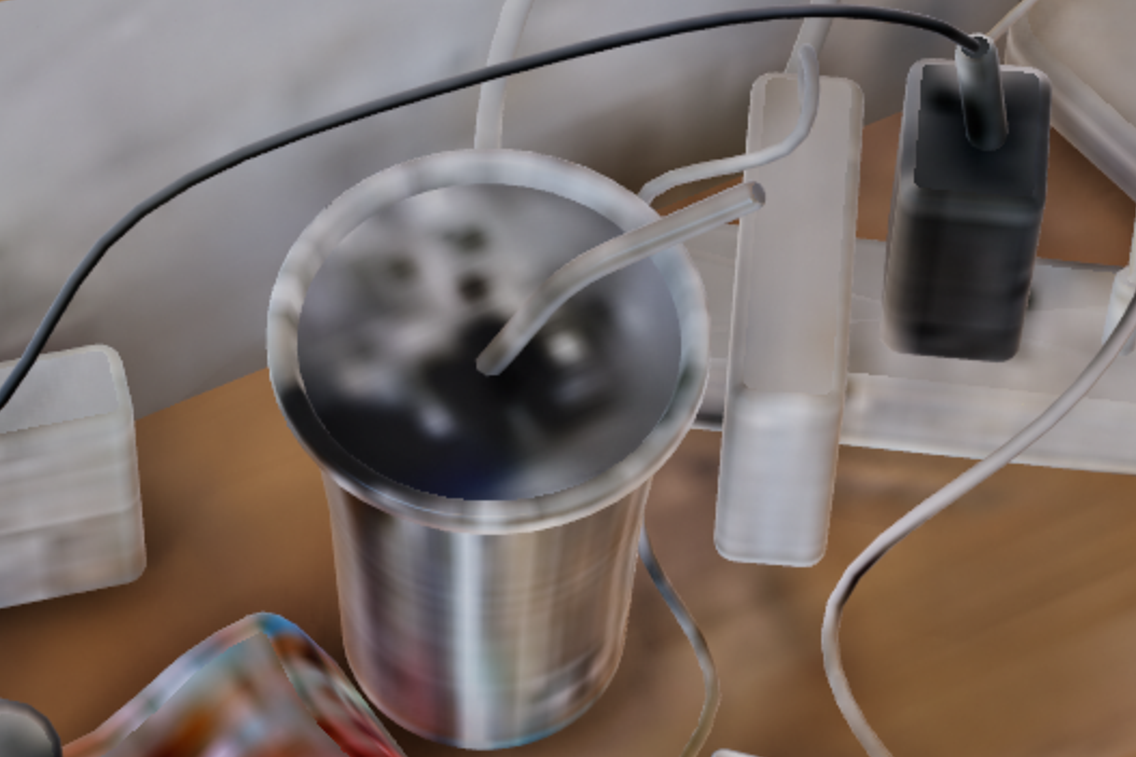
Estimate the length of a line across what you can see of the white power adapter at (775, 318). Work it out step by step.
Real size ≈ 2.5 cm
Edge pixels: (731, 315), (848, 324)
Size in the image = √((848 - 731)² + (324 - 315)²) = 117 px
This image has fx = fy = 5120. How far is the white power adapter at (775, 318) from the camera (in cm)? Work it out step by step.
Depth = focal length × real size / size in the image = 5120 × 2.5 / 117 = 109.4 cm
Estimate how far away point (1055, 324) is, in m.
1.146
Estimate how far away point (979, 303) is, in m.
1.118
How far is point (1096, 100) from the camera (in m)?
1.187
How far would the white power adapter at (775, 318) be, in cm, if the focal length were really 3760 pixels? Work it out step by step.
Depth = focal length × real size / size in the image = 3760 × 2.5 / 117 = 80.3 cm
